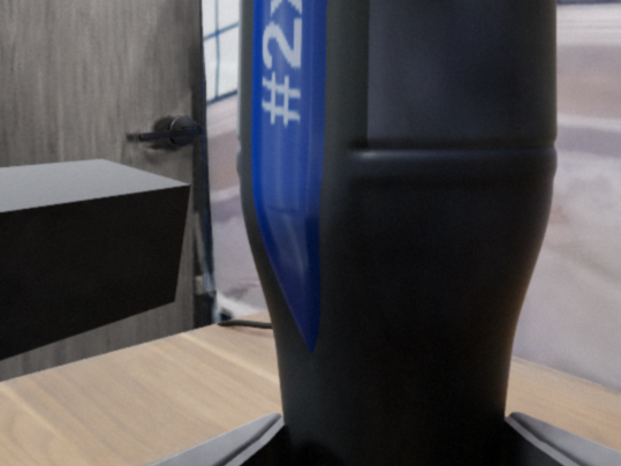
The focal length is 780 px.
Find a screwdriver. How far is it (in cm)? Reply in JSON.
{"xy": [438, 179], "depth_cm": 6.7}
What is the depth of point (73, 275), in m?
0.136
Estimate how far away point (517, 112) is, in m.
0.071
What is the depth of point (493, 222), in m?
0.070
